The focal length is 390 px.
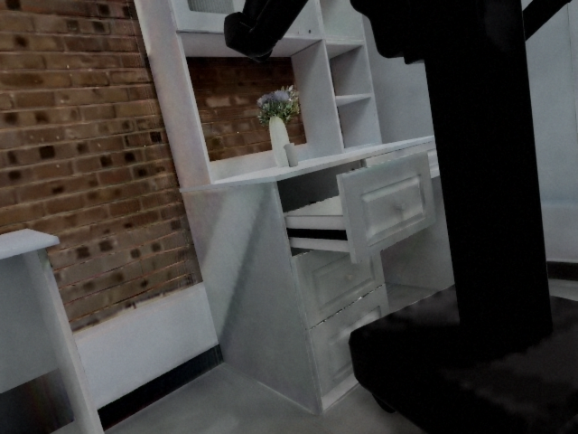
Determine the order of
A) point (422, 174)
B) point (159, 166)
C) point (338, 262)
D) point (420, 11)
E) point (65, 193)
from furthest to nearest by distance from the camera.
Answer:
point (159, 166)
point (65, 193)
point (338, 262)
point (422, 174)
point (420, 11)

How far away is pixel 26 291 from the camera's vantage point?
45.17 inches

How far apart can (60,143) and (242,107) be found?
0.788 meters

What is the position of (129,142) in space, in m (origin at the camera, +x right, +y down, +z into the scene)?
(-0.608, -0.284, 1.477)

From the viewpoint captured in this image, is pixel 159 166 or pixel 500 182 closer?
pixel 500 182

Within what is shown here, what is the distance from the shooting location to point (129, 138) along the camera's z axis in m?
1.477

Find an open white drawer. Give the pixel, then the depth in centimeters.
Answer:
(358, 221), 94.6 centimeters

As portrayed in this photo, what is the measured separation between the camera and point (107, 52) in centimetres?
143.2

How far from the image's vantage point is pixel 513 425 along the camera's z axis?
710mm

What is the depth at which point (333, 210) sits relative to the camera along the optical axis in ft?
4.368

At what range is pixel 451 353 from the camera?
0.956 m

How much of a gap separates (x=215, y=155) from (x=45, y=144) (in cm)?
64.2

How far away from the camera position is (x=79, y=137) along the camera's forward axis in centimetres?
136.6

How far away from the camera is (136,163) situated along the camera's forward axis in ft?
4.918

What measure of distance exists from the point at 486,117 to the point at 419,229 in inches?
15.27

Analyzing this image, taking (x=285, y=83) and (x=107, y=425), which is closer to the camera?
(x=107, y=425)

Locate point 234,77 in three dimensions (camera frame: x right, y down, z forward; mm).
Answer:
(-251, -640, 1778)

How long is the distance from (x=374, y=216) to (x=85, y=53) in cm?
117.4
